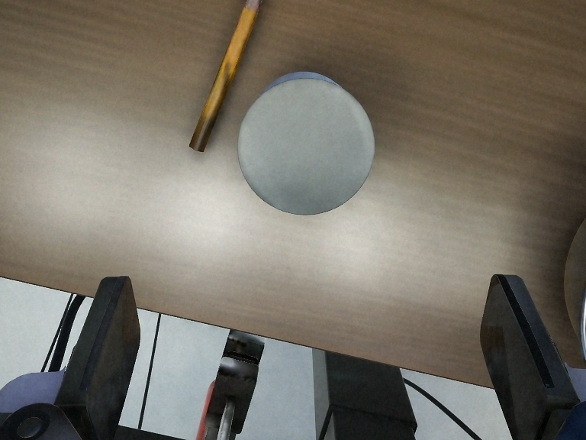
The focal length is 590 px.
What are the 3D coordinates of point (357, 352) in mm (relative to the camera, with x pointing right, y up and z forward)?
(30, -62, 273)

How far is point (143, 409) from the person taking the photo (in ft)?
1.952

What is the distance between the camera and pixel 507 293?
0.433ft

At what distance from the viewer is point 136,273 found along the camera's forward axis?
0.262 metres

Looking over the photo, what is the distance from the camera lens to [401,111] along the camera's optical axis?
0.242 meters

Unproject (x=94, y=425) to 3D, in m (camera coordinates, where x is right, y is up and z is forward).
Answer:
(-0.039, -0.040, 0.113)

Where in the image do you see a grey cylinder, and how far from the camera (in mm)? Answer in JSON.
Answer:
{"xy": [312, 165], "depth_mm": 185}

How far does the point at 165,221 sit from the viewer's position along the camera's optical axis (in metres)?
0.255

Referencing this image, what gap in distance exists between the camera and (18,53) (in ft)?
0.775

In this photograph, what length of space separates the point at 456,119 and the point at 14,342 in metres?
1.017

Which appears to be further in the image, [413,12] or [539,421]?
[413,12]

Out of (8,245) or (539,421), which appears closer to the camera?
(539,421)

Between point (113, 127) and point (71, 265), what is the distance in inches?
2.59

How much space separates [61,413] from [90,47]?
172mm

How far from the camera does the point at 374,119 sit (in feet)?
0.797

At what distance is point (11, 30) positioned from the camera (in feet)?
0.767

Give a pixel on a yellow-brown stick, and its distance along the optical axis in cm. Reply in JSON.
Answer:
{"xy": [229, 60], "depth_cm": 23.0}

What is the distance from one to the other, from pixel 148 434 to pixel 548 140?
0.234 metres

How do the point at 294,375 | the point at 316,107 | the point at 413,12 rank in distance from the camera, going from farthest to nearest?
1. the point at 294,375
2. the point at 413,12
3. the point at 316,107
